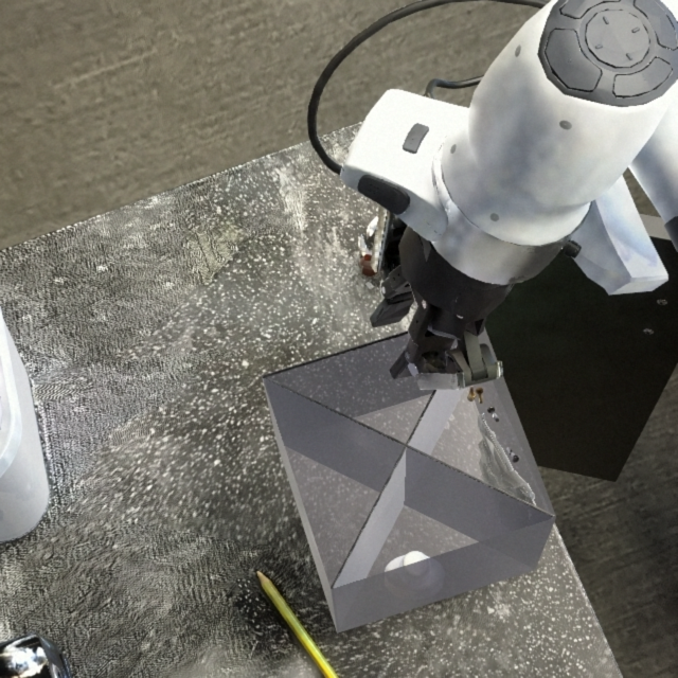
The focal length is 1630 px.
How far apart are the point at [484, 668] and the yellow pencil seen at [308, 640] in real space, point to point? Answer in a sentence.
The segment joining the point at [484, 668] and the yellow pencil seen at [308, 640] has a length of 126 millimeters.

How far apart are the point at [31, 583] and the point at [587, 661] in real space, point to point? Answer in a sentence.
The segment joining the point at [31, 583] and the point at [587, 661] has a length of 404 millimeters.

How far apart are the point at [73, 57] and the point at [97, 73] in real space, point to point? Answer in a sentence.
The segment joining the point at [73, 57] and the point at [97, 73] has a length of 44 millimeters.

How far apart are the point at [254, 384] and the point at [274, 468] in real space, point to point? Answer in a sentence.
The segment joining the point at [254, 384] and the point at [274, 468] has a length of 68 millimeters.

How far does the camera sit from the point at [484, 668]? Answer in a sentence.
Along the camera's viewing axis, the point at [484, 668] is 1156 millimeters out.

